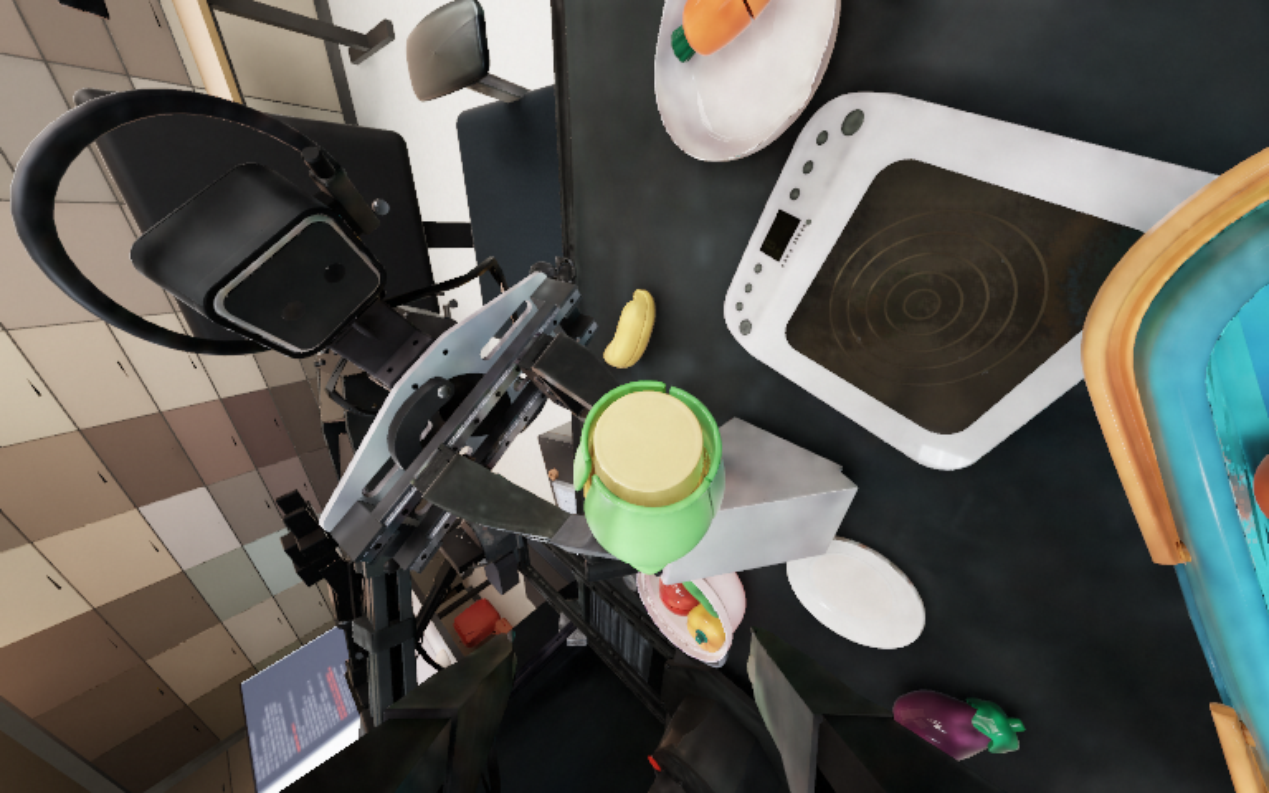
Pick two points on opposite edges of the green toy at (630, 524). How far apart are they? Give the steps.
Physical size: about 3.1 cm
Edge pixels: (588, 523), (708, 528)
Apparent size = sqrt((708 - 588)^2 + (528 - 523)^2) = 120 px
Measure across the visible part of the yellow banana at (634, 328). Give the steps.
Physical size: about 7.9 cm
Edge pixels: (618, 366), (650, 294)
Apparent size = sqrt((650 - 618)^2 + (366 - 294)^2) = 79 px
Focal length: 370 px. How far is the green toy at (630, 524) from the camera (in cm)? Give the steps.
Distance = focal length * physical size / apparent size = 370 * 3.1 / 120 = 9.6 cm
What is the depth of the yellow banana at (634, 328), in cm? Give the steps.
Distance = focal length * physical size / apparent size = 370 * 7.9 / 79 = 37.0 cm
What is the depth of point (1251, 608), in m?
0.095
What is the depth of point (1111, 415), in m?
0.105
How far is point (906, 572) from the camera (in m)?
0.278
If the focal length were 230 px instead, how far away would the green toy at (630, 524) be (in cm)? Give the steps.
Distance = focal length * physical size / apparent size = 230 * 3.1 / 120 = 5.9 cm
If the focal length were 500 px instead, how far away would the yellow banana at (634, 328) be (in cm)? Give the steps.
Distance = focal length * physical size / apparent size = 500 * 7.9 / 79 = 50.0 cm
